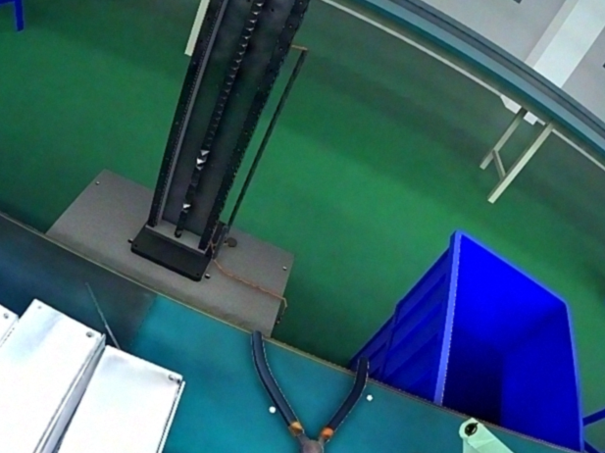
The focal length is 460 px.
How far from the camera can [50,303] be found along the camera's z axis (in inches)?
15.19

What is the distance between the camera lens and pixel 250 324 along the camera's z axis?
0.936 metres

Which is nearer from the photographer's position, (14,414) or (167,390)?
(14,414)

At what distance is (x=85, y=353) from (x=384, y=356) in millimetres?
938

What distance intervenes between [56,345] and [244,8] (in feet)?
1.927

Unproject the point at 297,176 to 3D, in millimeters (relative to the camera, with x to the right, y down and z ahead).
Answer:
(-21, -217, 2016)

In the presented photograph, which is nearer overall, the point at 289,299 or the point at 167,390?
the point at 167,390

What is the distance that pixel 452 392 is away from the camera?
3.578 feet

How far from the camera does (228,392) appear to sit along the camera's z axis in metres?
0.405

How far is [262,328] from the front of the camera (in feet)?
3.081

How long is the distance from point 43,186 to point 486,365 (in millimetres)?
1529

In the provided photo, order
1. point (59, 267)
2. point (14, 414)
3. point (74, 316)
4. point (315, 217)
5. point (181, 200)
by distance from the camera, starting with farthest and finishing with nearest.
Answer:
point (315, 217)
point (181, 200)
point (59, 267)
point (74, 316)
point (14, 414)

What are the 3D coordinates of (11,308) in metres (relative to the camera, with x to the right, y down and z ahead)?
(-0.270, 0.073, 0.363)

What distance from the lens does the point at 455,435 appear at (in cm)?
46.8

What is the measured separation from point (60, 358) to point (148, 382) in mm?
56

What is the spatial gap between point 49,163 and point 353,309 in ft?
4.000

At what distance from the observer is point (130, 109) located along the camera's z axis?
1.895m

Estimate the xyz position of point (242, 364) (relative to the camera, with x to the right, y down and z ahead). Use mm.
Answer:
(-58, 134, 433)

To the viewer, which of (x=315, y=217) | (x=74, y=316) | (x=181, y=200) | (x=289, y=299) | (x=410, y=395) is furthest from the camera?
(x=315, y=217)

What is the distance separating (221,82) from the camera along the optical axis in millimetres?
746

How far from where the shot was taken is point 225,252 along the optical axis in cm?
104.6

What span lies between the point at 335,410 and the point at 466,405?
0.800m

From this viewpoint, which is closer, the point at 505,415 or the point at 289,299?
the point at 505,415
